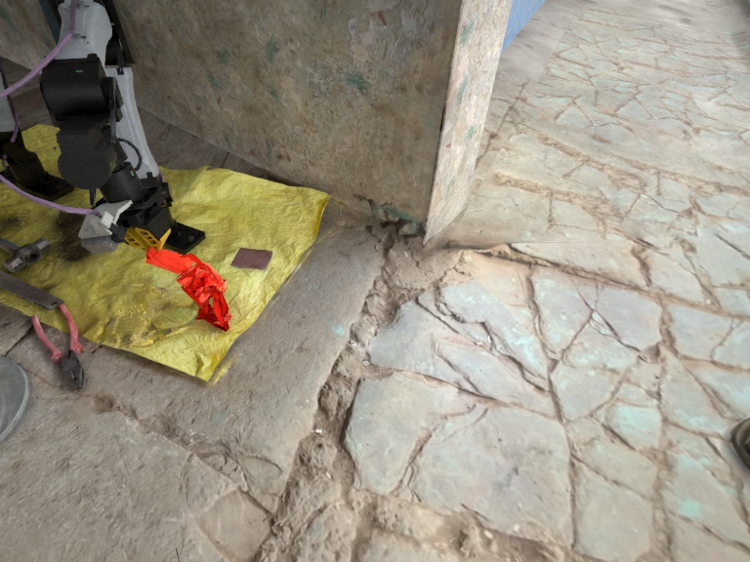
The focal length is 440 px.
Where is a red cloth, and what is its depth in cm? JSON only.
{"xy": [220, 319], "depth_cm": 76.1}
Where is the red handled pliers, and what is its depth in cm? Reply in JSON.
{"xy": [71, 365], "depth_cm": 75.1}
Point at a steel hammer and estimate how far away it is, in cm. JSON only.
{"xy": [29, 253], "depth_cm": 90.6}
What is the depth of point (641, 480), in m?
0.720
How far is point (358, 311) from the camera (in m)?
0.878
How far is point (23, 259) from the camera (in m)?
0.899
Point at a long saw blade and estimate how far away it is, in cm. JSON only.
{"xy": [25, 287], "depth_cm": 86.6}
